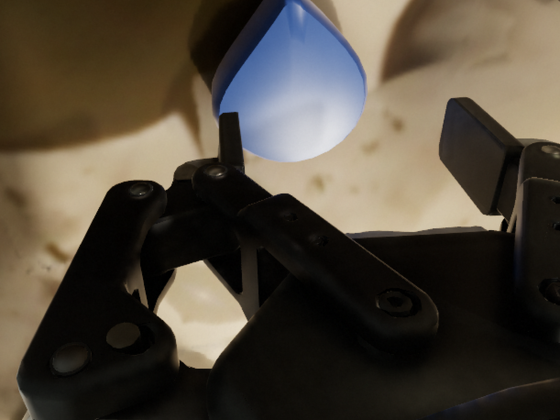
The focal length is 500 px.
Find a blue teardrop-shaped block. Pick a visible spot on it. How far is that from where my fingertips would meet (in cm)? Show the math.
Where the fingertips would meet: at (337, 123), depth ≈ 16.9 cm
Blue teardrop-shaped block: at (281, 92), depth ≈ 19.8 cm
Ahead = object depth - fingertip depth = 19.8 - 16.9 = 2.9 cm
Right of the fingertips ≈ -1.6 cm
Down from the fingertips ≈ -1.7 cm
Distance = √(ahead² + right² + down²) = √(2.9² + (-1.6)² + (-1.7)²) = 3.7 cm
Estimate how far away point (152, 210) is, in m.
0.110
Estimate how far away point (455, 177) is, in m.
0.156
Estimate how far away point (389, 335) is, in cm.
7.2
